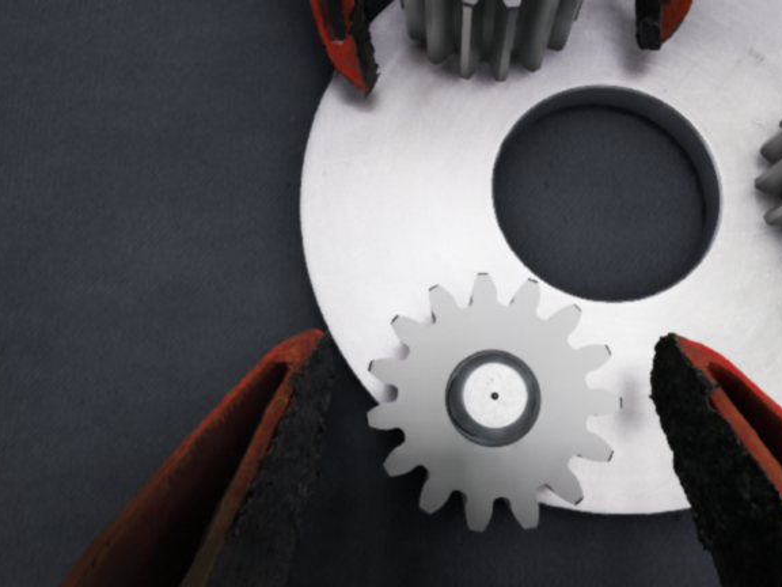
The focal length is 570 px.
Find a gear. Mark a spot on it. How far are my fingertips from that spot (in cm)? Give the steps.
Where the fingertips would meet: pixel (485, 382), depth ~ 9.8 cm
Gear: pixel (517, 464), depth ~ 9.1 cm
Ahead = object depth - fingertip depth = 9.1 - 9.8 = -0.7 cm
Right of the fingertips ~ 0.5 cm
Down from the fingertips ~ 1.2 cm
Distance = sqrt(ahead**2 + right**2 + down**2) = sqrt((-0.7)**2 + 0.5**2 + 1.2**2) = 1.5 cm
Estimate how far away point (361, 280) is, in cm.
12.3
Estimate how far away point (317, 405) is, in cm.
9.0
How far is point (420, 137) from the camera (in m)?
0.130
